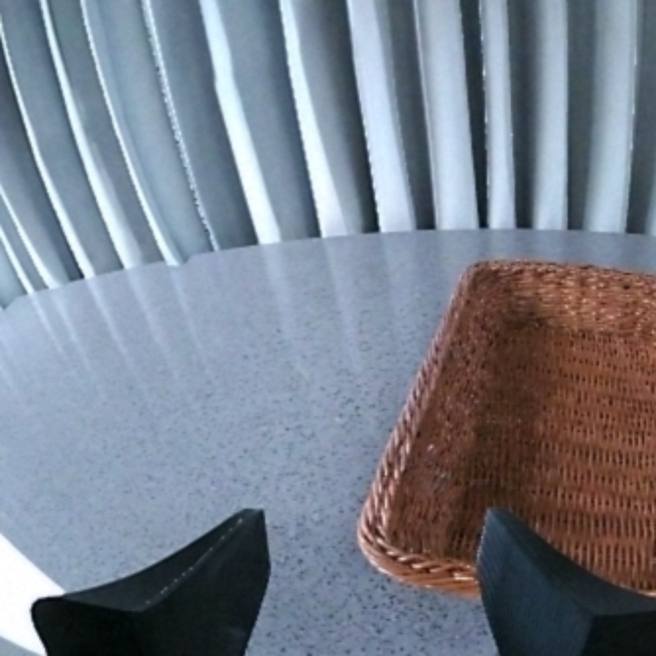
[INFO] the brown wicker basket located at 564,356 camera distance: 38.5 cm
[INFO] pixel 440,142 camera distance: 62.8 cm
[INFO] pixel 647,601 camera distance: 5.0 cm
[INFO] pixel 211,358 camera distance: 53.1 cm
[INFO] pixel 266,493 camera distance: 34.9 cm
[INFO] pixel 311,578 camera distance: 27.9 cm
